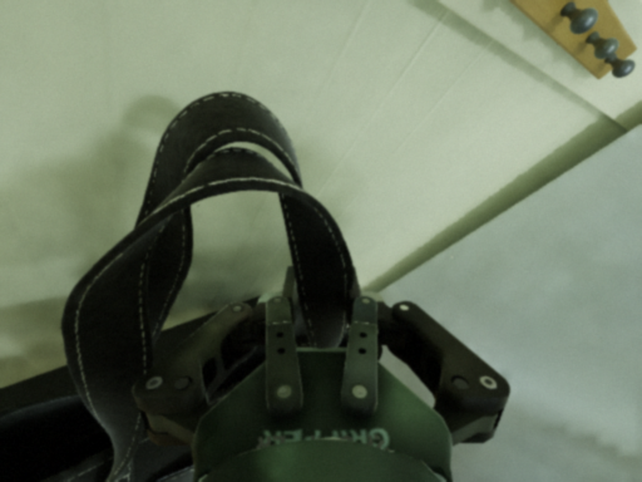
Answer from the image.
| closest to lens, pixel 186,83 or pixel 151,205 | pixel 151,205 |
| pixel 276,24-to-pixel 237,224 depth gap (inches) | 8.5 |
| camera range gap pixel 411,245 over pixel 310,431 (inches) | 31.7 |
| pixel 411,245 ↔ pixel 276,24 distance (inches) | 30.3 |
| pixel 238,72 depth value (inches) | 9.3 |
